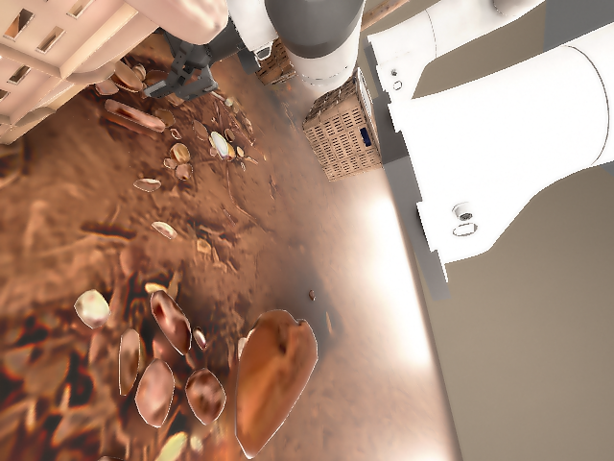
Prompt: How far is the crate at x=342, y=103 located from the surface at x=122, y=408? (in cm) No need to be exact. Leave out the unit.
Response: 105

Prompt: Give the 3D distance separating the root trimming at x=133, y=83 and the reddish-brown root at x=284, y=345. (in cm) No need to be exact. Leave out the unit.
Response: 51

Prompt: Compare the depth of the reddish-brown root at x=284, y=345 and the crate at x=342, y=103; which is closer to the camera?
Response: reddish-brown root

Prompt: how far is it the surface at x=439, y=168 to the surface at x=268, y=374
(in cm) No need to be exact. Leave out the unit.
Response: 41

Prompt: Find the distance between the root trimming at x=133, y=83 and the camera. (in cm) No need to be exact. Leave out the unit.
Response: 40

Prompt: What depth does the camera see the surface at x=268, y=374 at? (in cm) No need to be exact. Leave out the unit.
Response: 43

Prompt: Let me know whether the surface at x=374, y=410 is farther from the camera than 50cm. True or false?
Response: true

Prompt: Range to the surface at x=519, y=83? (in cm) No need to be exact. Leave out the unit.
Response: 21

